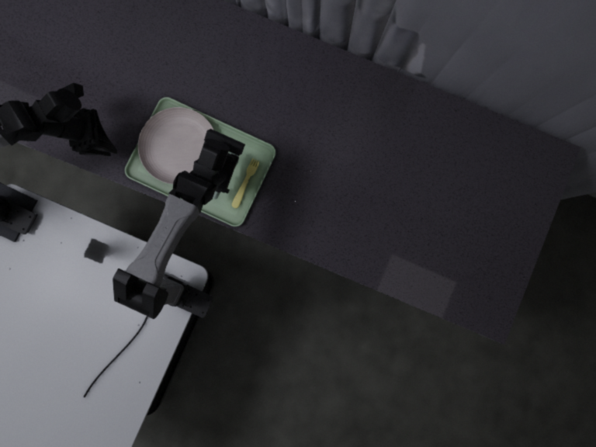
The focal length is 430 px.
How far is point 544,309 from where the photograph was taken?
2.094 meters

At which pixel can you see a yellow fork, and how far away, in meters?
(240, 194), 1.234 meters

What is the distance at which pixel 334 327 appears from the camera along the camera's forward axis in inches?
80.95

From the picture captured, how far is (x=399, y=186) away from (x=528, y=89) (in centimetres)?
41.3

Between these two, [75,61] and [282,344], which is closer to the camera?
[75,61]

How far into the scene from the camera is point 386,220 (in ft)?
4.120

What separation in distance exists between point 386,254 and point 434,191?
23.4 centimetres

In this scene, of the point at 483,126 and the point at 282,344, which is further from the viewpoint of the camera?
the point at 282,344

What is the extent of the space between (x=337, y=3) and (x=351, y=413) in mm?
1718

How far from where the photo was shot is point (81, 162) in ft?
4.075

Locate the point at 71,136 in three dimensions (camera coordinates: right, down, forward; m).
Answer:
(-0.547, -0.209, 1.053)

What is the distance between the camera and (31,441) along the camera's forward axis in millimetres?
1268

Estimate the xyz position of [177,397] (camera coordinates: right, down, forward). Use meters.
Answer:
(-0.557, 0.804, 2.008)

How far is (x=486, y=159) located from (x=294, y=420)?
1442mm

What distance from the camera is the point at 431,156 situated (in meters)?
1.275

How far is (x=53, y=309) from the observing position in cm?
130.0

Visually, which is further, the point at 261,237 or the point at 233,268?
the point at 233,268

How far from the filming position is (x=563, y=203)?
84.20 inches
